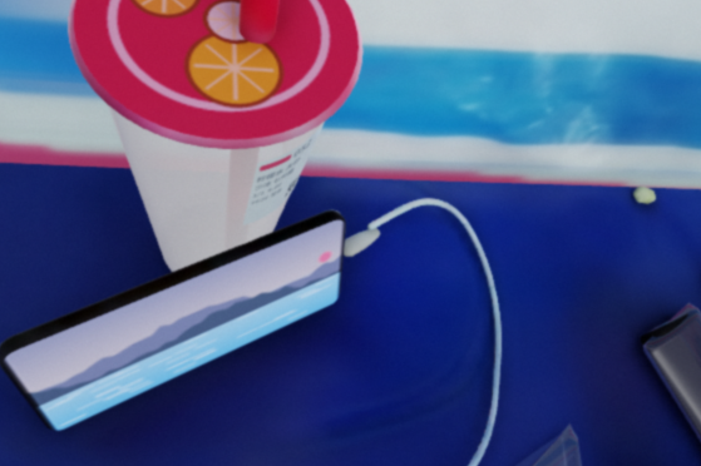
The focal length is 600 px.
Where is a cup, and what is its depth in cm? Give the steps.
Position in the image: (212, 64)
Edges: (114, 122), (354, 15)
Size in the image = √((354 − 114)² + (122 − 15)²) = 263 px
Real size ≈ 8.9 cm
Depth = focal length × real size / size in the image = 600 × 8.9 / 263 = 20.3 cm
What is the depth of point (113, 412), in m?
0.30
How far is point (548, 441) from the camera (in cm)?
34.0
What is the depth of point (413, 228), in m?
0.38
